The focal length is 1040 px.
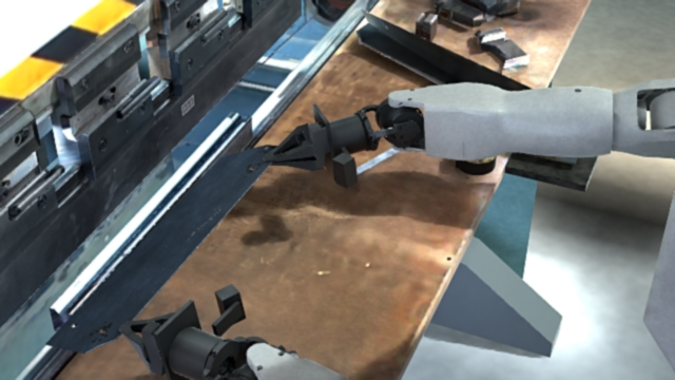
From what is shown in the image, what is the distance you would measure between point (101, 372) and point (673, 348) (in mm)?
697

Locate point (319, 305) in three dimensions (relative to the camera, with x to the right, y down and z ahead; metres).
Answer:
(-0.025, 0.158, 1.425)

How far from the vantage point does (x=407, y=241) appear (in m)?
1.534

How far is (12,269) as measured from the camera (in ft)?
4.010

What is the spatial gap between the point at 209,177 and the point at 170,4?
27.5cm

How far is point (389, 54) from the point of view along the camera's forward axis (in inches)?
76.58

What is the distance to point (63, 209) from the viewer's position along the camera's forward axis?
1.294 metres

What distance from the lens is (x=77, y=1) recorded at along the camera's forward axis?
4.032 feet

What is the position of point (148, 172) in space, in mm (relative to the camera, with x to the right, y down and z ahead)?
(-268, -25, 1471)

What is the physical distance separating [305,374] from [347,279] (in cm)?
37.8

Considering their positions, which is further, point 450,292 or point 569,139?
point 450,292

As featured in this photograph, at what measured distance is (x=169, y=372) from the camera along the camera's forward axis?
3.961ft

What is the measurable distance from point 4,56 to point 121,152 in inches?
10.14

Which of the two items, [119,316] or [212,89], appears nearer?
[119,316]

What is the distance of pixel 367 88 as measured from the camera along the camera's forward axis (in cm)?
187.7

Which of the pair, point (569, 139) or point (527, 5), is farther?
point (527, 5)

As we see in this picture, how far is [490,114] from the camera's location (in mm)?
1524
